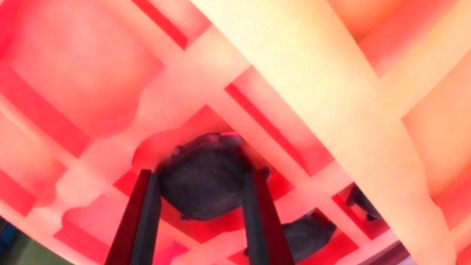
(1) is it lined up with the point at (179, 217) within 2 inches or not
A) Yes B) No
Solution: A
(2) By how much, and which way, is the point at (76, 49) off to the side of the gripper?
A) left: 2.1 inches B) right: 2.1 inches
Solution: A
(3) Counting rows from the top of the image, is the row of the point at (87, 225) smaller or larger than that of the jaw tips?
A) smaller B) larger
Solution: B
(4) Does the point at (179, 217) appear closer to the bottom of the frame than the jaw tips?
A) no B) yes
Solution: B
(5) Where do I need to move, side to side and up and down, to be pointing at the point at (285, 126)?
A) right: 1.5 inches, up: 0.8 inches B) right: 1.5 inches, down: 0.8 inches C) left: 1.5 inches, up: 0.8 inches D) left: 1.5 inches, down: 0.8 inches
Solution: A
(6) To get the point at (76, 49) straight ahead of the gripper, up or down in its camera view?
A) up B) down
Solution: A
